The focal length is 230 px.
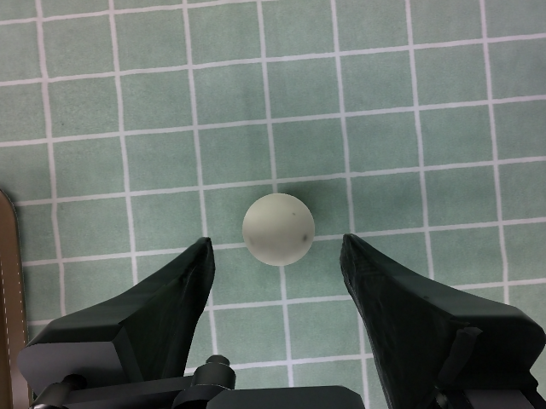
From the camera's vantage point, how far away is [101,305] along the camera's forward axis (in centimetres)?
6.3

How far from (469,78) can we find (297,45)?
0.371 feet

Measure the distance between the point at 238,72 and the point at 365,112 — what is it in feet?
0.281

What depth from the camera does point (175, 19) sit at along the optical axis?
0.148 metres

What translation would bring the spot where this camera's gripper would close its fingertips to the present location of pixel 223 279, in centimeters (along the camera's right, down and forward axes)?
(-3.5, 2.4, 2.8)

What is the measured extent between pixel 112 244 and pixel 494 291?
0.250 metres

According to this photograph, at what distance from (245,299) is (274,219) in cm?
7.0

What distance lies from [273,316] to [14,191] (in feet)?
0.615

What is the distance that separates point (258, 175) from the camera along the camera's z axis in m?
0.147

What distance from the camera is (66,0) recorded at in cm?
14.9

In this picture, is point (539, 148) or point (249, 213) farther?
point (539, 148)

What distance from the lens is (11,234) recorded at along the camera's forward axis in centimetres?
14.5

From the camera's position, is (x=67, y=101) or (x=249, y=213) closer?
(x=249, y=213)

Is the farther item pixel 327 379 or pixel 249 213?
pixel 327 379

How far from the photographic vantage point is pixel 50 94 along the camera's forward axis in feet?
0.490

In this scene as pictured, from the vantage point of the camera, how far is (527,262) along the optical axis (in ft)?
0.482

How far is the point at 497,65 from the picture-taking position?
0.148 m

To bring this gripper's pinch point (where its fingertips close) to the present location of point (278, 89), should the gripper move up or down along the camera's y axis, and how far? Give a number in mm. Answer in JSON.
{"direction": "up", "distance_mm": 99}

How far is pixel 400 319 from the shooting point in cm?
6.7

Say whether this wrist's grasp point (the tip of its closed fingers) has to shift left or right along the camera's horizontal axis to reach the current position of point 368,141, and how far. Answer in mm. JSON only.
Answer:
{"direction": "right", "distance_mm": 58}

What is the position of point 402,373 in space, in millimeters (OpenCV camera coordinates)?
(37, 48, 65)

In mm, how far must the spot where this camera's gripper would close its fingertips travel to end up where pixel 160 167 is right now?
94

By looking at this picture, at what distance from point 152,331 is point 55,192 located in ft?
0.474

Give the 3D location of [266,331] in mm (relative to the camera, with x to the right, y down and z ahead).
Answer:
(-4, 82, 149)

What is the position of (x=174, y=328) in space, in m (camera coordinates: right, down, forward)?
(-0.034, 0.042, 0.078)
